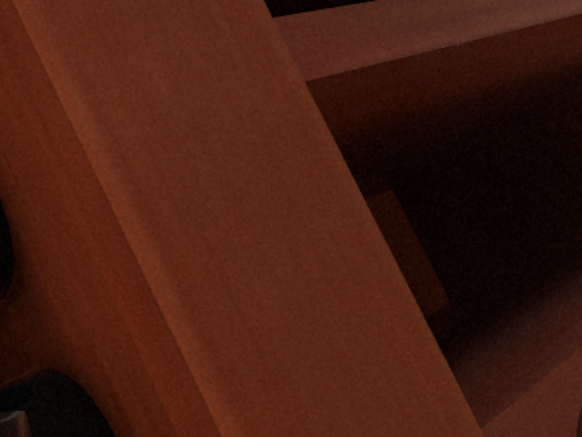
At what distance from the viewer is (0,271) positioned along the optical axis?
0.32m

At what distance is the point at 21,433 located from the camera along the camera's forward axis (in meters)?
0.11

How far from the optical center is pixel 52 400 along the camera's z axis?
306mm

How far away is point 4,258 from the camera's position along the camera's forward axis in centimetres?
32.2

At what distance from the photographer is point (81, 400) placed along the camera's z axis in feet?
1.01

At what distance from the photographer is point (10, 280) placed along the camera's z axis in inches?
12.97

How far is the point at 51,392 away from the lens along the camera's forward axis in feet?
1.02

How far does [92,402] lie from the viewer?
311 mm
